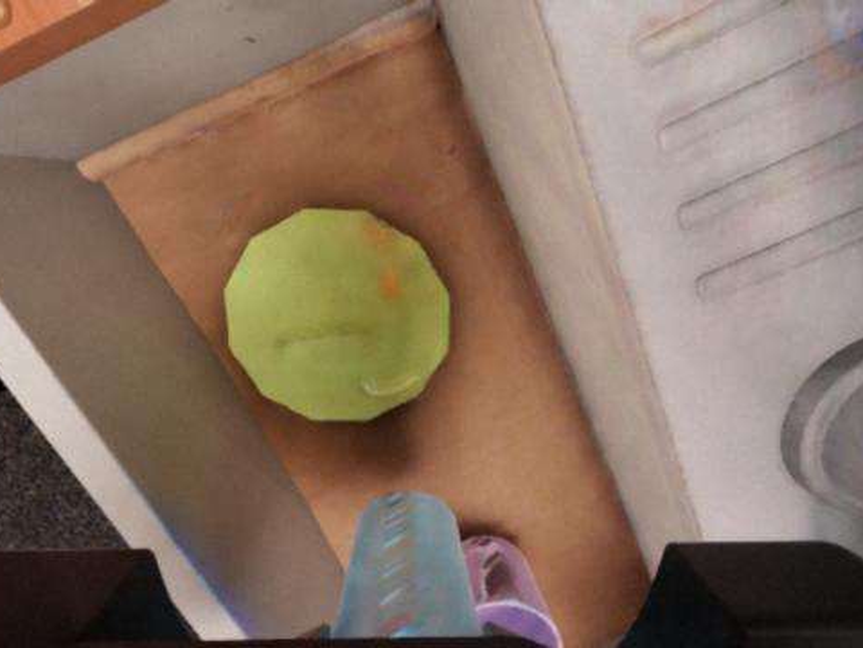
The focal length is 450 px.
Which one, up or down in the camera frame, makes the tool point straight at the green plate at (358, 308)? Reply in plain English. Up, toward the green plate.
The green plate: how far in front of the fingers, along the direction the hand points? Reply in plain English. That'd be 86 mm.
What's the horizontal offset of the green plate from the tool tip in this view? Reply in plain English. That's 19 mm to the left.
